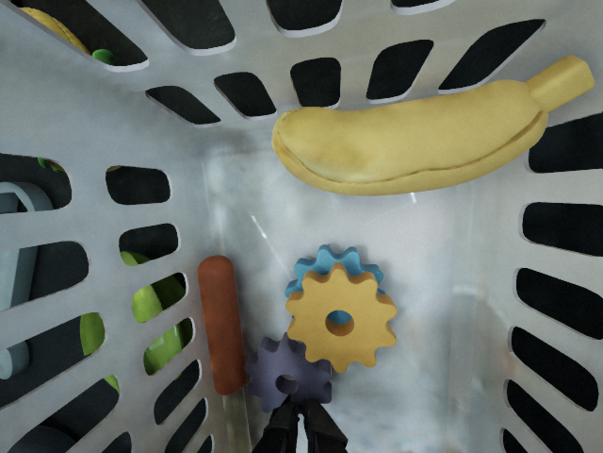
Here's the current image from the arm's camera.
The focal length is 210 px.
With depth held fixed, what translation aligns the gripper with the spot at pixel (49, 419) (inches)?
Left by 8.7 inches / down by 2.6 inches

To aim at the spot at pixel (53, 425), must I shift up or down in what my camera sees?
Down

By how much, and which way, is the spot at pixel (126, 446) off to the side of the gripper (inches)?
Left by 5.7 inches

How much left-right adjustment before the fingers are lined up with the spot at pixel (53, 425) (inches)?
Left by 8.6 inches

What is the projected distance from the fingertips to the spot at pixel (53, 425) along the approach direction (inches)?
2.6 inches

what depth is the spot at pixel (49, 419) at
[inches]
7.3 inches

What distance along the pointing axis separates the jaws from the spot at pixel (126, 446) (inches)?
2.2 inches

